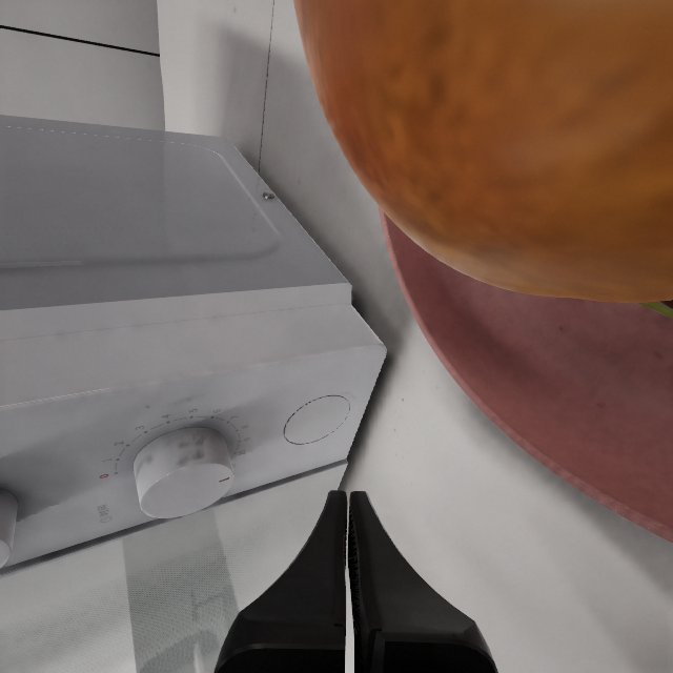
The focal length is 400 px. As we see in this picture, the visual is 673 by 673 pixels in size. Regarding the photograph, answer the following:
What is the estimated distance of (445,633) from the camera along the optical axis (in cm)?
7.3

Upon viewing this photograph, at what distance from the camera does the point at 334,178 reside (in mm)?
243

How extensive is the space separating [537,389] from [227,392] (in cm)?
11.1

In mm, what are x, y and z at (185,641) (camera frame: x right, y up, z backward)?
(-124, -250, -326)

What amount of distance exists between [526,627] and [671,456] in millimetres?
108

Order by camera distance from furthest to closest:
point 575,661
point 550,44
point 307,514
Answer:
point 307,514
point 575,661
point 550,44

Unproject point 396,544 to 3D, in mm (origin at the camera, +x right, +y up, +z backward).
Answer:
(36, -123, -236)

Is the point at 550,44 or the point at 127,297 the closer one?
the point at 550,44

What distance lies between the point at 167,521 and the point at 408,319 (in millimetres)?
155

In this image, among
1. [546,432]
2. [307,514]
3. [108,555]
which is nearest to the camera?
[546,432]

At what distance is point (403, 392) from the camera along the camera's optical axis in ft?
0.691

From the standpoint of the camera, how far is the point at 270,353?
16.1cm

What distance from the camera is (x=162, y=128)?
855 mm

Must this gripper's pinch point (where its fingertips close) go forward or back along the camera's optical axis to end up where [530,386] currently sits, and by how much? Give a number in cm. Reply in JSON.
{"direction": "back", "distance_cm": 2.2}

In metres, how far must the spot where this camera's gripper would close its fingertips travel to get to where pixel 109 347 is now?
0.107

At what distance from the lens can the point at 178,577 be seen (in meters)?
0.241

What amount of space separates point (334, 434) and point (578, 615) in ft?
0.408

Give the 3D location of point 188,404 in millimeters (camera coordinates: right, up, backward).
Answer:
(-57, -26, -152)

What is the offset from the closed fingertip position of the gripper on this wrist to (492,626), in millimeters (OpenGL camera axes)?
(65, -62, -30)

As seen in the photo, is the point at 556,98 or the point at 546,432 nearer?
the point at 556,98

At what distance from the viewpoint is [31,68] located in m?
0.710

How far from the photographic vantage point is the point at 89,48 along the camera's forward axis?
728 millimetres

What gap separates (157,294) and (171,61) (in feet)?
2.182

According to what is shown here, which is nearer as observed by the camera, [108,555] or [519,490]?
[519,490]

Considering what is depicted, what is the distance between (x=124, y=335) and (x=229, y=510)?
4.56 inches

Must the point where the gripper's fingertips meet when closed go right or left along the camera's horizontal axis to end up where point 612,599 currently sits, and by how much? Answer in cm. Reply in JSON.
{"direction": "right", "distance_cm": 8.4}

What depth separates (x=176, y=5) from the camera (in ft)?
1.855
